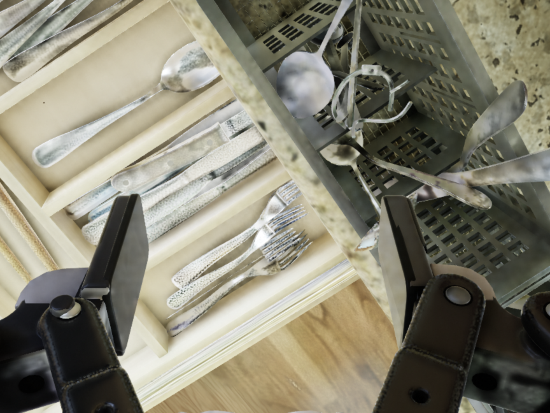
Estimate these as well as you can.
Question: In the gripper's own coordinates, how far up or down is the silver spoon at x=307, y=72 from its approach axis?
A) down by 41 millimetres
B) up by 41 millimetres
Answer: A

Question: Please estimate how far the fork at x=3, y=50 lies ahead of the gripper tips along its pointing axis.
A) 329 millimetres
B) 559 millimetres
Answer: A

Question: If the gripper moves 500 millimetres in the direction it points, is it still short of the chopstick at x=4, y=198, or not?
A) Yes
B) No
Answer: B

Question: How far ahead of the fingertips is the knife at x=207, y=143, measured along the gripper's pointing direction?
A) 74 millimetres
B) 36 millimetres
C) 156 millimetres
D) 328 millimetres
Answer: D

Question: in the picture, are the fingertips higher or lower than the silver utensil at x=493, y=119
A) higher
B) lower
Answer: B

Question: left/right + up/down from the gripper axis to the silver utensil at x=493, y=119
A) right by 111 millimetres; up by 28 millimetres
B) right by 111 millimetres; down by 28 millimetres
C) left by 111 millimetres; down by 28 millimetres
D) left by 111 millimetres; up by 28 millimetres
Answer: B

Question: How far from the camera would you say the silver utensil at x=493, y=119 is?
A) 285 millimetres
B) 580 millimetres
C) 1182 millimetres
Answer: A

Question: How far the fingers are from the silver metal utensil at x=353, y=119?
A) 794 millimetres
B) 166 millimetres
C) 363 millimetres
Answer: B

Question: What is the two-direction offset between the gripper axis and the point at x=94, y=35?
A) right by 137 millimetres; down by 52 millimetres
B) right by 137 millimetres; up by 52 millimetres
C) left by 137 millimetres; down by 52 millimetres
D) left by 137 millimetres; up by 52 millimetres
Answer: C

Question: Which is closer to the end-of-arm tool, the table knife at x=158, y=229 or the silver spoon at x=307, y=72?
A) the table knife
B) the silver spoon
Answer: B

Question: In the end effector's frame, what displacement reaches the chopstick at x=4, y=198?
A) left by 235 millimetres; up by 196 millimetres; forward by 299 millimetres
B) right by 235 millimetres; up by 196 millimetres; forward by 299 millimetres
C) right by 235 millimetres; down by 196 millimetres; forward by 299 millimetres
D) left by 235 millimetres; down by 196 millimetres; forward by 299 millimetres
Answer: D

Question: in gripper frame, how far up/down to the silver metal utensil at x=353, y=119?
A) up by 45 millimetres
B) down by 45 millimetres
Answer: B

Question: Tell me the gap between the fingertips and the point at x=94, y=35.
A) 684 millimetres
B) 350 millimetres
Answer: B

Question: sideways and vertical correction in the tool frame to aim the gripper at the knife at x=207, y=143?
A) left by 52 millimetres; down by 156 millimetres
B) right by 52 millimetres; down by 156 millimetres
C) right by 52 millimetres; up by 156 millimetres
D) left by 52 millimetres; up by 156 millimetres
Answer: A

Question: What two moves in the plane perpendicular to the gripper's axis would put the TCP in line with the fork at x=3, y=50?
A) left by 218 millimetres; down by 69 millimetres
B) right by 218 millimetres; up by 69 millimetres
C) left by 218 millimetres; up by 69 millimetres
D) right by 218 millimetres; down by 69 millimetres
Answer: A

